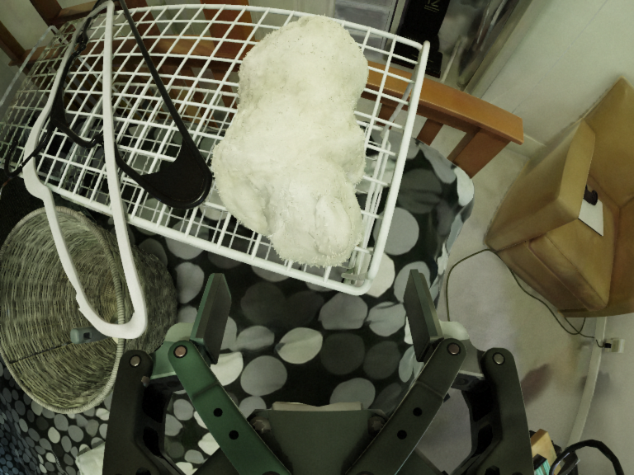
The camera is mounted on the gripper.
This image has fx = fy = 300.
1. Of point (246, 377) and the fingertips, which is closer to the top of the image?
The fingertips.
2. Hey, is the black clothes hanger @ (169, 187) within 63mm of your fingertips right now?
No.
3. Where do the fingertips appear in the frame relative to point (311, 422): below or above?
Above.
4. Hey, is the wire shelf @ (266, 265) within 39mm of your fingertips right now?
No.
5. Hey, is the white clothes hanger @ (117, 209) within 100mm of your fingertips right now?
No.
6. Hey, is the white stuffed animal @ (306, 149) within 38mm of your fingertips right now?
No.
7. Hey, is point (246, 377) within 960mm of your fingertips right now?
Yes.
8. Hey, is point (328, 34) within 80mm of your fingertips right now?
No.
